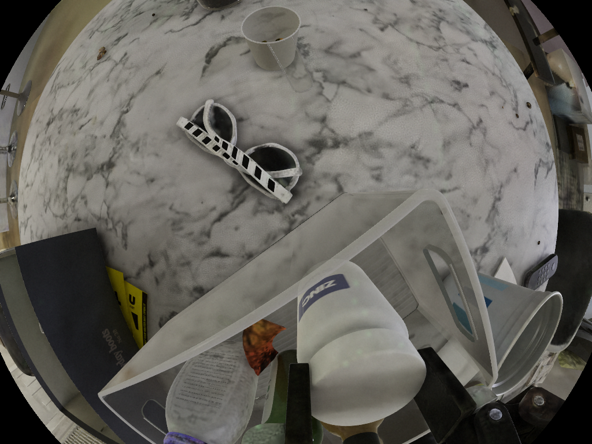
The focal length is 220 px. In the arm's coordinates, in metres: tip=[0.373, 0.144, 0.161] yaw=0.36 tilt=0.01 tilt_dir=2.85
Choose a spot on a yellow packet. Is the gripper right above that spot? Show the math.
Yellow packet: pixel (132, 298)
Going straight down, the gripper lands at: (333, 292)
Offset right in the picture ≈ -0.222 m
Offset up in the picture ≈ -0.044 m
Picture right, in the arm's axes = (cos(yaw), sin(yaw)) = (cos(0.36), sin(0.36)) = (0.936, 0.352)
Picture up, in the arm's axes = (-sin(yaw), cos(yaw)) = (-0.352, 0.936)
Move = offset right * picture right + offset up * picture up = -0.222 * (0.936, 0.352) + (-0.044) * (-0.352, 0.936) = (-0.192, -0.119) m
Target = tip + move = (0.373, 0.144) + (-0.192, -0.119) = (0.181, 0.025) m
Distance to move = sqrt((-0.192)^2 + (-0.119)^2) = 0.226 m
Lined up (within 0.02 m)? 0.226 >= 0.02, so no
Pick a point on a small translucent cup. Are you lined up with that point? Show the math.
Small translucent cup: pixel (269, 33)
Going straight down, the gripper lands at: (333, 292)
Offset right in the picture ≈ -0.051 m
Offset up in the picture ≈ 0.227 m
Picture right, in the arm's axes = (cos(yaw), sin(yaw)) = (cos(0.36), sin(0.36)) = (0.936, 0.352)
Picture up, in the arm's axes = (-sin(yaw), cos(yaw)) = (-0.352, 0.936)
Move = offset right * picture right + offset up * picture up = -0.051 * (0.936, 0.352) + 0.227 * (-0.352, 0.936) = (-0.128, 0.195) m
Target = tip + move = (0.373, 0.144) + (-0.128, 0.195) = (0.245, 0.339) m
Distance to move = sqrt((-0.128)^2 + 0.195^2) = 0.233 m
Lined up (within 0.02 m)? 0.233 >= 0.02, so no
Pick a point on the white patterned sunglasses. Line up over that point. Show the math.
White patterned sunglasses: pixel (272, 169)
Going straight down, the gripper lands at: (333, 292)
Offset right in the picture ≈ -0.047 m
Offset up in the picture ≈ 0.091 m
Picture right, in the arm's axes = (cos(yaw), sin(yaw)) = (cos(0.36), sin(0.36)) = (0.936, 0.352)
Picture up, in the arm's axes = (-sin(yaw), cos(yaw)) = (-0.352, 0.936)
Move = offset right * picture right + offset up * picture up = -0.047 * (0.936, 0.352) + 0.091 * (-0.352, 0.936) = (-0.076, 0.069) m
Target = tip + move = (0.373, 0.144) + (-0.076, 0.069) = (0.297, 0.213) m
Distance to move = sqrt((-0.076)^2 + 0.069^2) = 0.103 m
Lined up before moving (within 0.02 m)? 0.103 >= 0.02, so no
